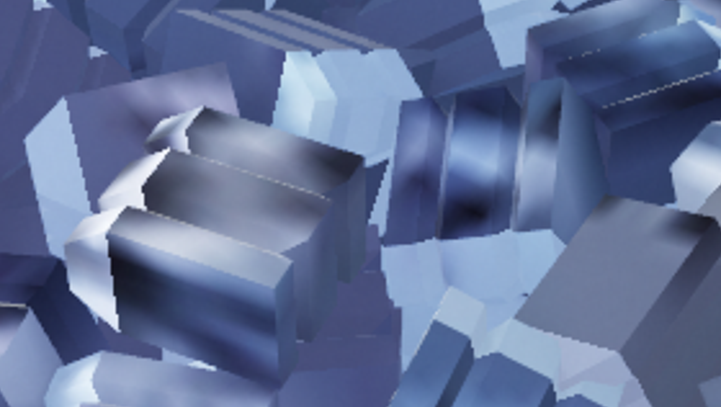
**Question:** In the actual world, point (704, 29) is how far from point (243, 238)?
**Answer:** The estimated distance from point (243, 238) to point (704, 29) is 2.6 inches.

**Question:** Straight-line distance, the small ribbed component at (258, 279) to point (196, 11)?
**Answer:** The estimated distance from point (196, 11) to the small ribbed component at (258, 279) is 2.2 inches.

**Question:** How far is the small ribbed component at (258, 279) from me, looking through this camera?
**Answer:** The range from the camera to the small ribbed component at (258, 279) is 7.4 inches.

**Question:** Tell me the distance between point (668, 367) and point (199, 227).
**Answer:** The segment joining point (668, 367) and point (199, 227) has a length of 1.8 inches.

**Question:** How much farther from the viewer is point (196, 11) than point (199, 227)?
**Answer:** How much farther point (196, 11) is than point (199, 227) from the camera: 1.6 inches.

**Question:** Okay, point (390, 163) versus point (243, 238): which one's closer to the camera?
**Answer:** Looking at point (390, 163) and point (243, 238), what sits nearer the lens is point (243, 238).

